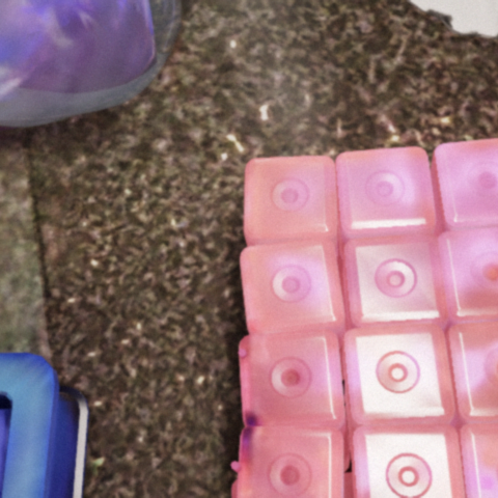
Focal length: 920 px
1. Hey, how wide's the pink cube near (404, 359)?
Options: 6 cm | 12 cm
6 cm
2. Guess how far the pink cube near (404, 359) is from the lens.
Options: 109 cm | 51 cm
51 cm
